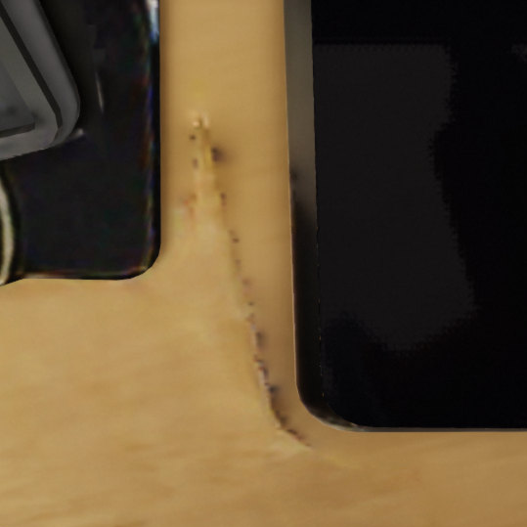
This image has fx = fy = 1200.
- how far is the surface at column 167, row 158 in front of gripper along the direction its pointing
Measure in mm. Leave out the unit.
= 83
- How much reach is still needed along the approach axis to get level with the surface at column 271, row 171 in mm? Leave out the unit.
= 82
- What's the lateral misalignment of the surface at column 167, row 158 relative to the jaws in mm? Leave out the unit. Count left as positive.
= 35
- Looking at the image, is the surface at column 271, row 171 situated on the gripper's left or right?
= left
